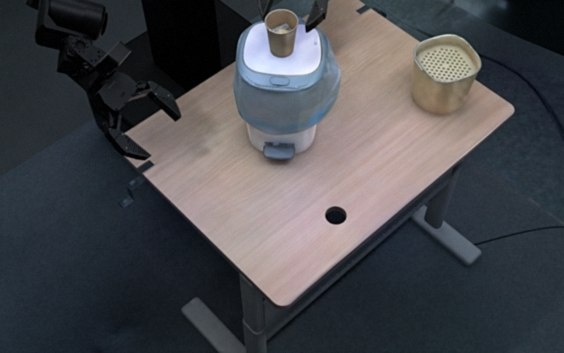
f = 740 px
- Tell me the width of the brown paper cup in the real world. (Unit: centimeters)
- 6 cm
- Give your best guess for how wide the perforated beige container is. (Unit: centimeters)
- 13 cm
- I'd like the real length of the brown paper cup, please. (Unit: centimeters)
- 10 cm
